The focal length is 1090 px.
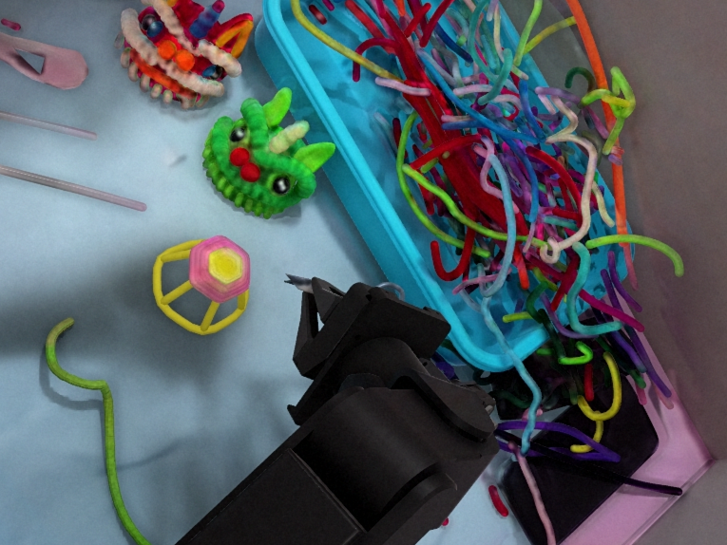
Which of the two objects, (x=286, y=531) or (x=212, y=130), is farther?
(x=212, y=130)

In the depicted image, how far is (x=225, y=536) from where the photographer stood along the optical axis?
21.79 inches

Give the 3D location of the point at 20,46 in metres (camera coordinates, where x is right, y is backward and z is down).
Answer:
(-0.256, -0.813, -0.169)

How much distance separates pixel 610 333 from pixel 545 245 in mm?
113

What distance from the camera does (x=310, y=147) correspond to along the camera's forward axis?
33.77 inches

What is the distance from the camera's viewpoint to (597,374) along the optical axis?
3.264ft

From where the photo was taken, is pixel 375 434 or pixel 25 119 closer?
pixel 375 434

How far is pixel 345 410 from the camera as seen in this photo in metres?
0.57

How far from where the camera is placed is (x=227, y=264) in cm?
79.9

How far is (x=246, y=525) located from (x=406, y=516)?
0.268 ft

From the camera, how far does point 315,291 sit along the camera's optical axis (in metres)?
0.73

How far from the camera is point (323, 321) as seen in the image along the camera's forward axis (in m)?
0.69

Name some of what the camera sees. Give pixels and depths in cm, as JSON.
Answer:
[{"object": "loose purple pipe cleaner", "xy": [578, 434], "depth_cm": 93.9}, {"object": "long black pipe cleaner", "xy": [666, 488], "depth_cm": 100.7}, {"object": "arched light blue pipe cleaner", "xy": [511, 217], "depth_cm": 82.4}]

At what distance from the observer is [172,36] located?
838 mm

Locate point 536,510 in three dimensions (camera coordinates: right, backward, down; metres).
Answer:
(0.148, -0.930, 0.204)

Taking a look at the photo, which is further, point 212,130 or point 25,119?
point 212,130

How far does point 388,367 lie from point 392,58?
1.280ft

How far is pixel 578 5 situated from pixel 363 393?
492 mm
